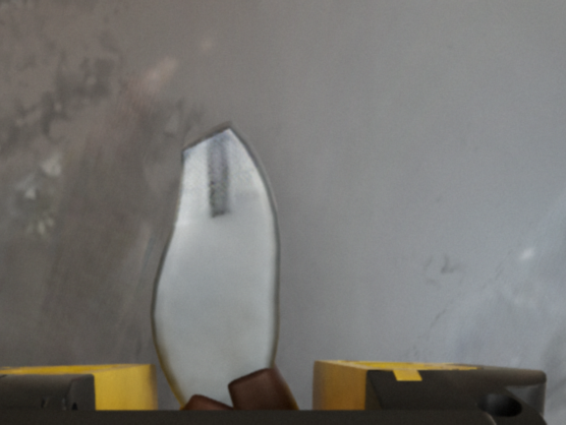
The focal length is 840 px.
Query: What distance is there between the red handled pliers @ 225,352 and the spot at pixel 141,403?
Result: From the red handled pliers @ 225,352 to the spot at pixel 141,403 it is 0.7 inches.
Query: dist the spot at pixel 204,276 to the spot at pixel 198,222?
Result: From the spot at pixel 204,276 to the spot at pixel 198,222 it is 0.4 inches.
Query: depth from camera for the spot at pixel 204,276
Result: The spot at pixel 204,276 appears at a camera distance of 6.3 inches.
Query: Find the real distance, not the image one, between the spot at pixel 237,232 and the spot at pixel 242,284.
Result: The distance of the spot at pixel 237,232 from the spot at pixel 242,284 is about 0.4 inches.
